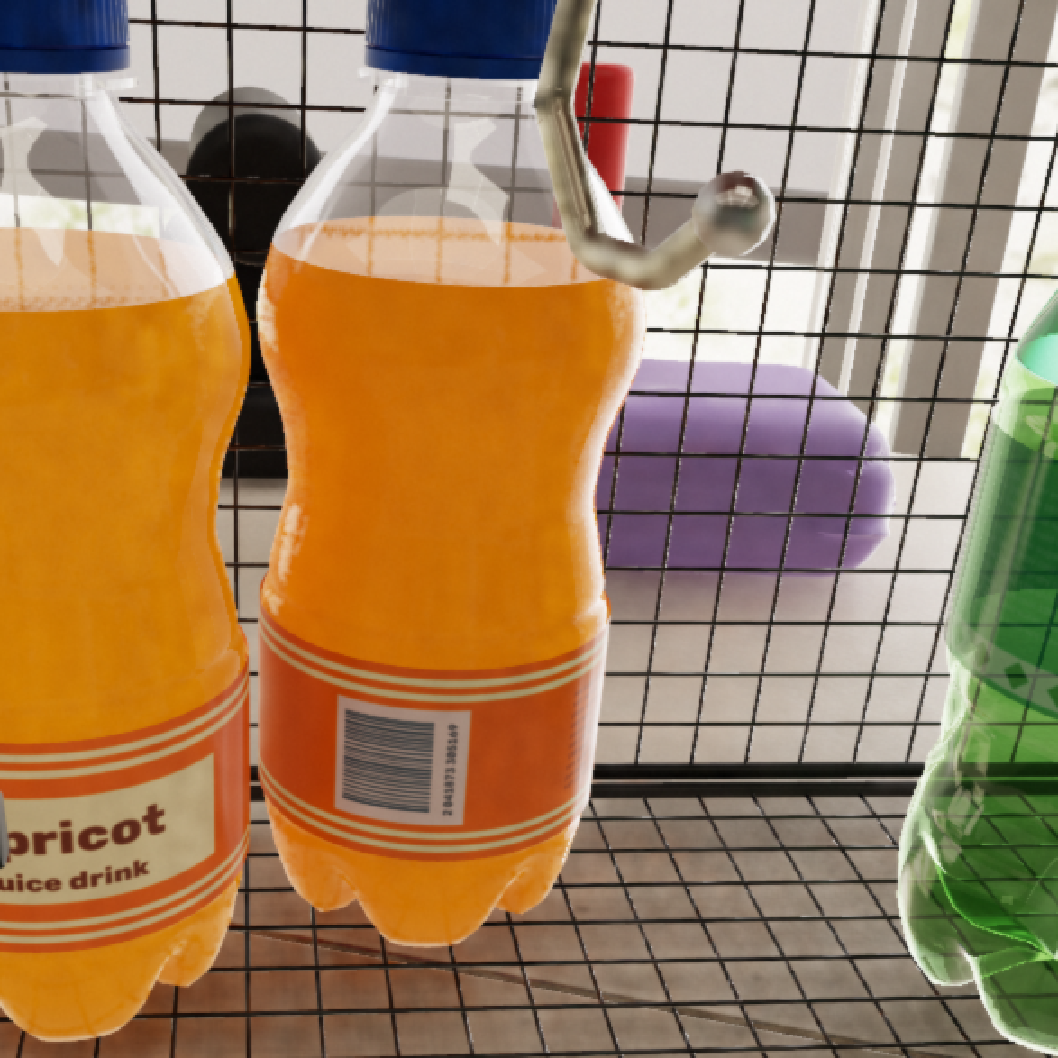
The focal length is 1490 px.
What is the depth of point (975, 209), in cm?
28.3
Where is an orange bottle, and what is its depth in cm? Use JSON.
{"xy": [464, 496], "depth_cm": 23.3}
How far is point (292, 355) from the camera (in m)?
0.230
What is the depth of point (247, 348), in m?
0.217
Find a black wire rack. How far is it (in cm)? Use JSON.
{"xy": [748, 790], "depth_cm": 33.7}
